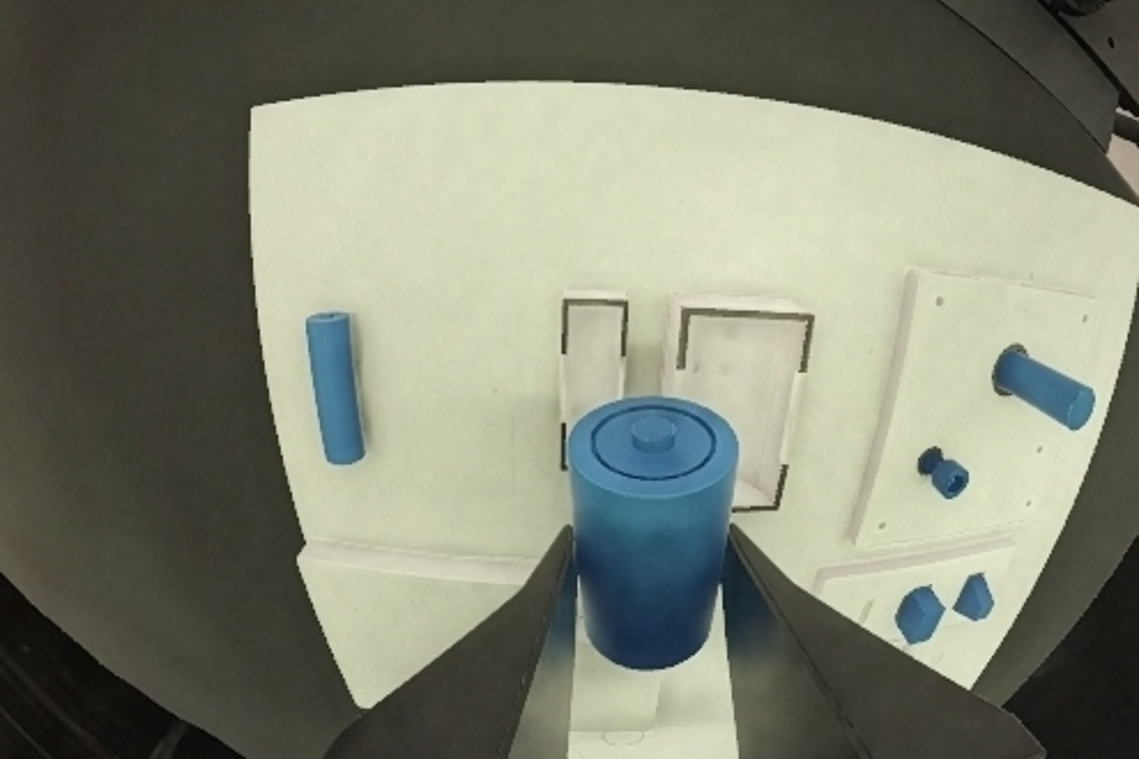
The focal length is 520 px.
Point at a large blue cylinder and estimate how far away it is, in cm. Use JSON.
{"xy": [629, 497], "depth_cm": 8.3}
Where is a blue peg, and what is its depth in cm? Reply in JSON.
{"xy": [1029, 378], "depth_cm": 14.4}
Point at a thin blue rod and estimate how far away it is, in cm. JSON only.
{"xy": [330, 399], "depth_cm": 14.6}
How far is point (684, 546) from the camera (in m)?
0.088
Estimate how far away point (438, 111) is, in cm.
13.6
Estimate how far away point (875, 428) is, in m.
0.174
